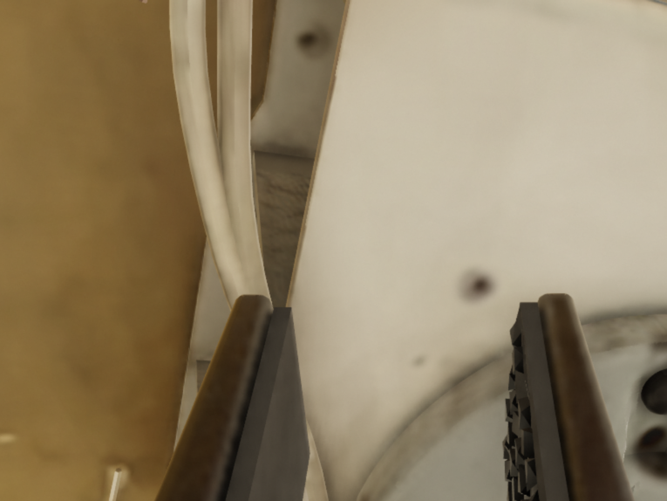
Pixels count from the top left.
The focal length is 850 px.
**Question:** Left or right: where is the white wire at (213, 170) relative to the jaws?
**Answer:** Should be left.

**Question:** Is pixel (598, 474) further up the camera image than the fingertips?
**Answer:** No.

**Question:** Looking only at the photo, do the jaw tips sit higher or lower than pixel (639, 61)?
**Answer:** The jaw tips are lower in the photo.

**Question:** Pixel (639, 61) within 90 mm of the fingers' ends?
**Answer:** yes

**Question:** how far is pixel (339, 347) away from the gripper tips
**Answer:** 45 mm away.

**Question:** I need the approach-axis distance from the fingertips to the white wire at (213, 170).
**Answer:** Around 31 mm to go.

